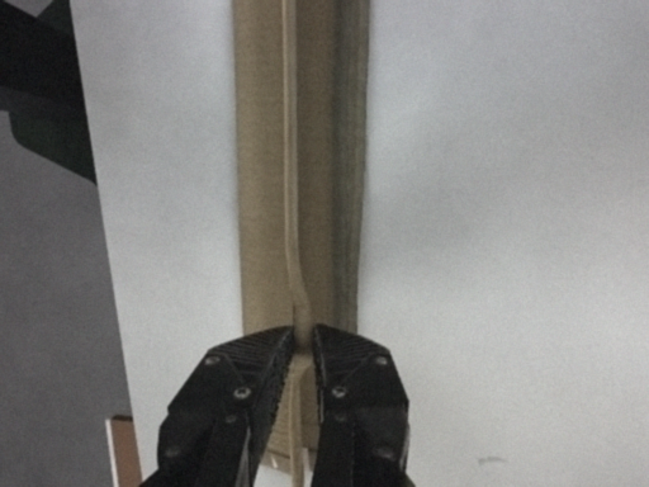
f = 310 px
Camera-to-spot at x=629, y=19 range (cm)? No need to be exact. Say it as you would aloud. Sixteen centimetres.
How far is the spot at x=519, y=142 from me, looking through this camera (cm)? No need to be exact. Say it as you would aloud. Eighteen centimetres.
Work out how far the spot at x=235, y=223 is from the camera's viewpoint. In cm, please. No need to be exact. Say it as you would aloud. Twenty-three centimetres.
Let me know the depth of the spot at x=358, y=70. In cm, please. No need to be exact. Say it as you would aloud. Nineteen centimetres.
